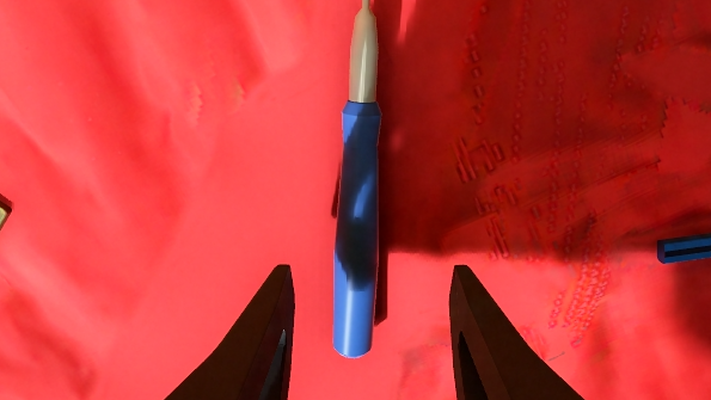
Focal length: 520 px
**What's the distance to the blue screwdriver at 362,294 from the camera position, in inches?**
It's roughly 5.5 inches from the lens.

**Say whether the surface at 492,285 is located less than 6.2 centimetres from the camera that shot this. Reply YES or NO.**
NO

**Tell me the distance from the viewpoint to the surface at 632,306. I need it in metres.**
The camera is 0.148 metres from the surface at 632,306.

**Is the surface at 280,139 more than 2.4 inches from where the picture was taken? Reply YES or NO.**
YES

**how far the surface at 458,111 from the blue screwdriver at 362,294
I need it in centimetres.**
I get 5.5 centimetres.

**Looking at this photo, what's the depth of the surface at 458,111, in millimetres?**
Estimated at 134 millimetres.

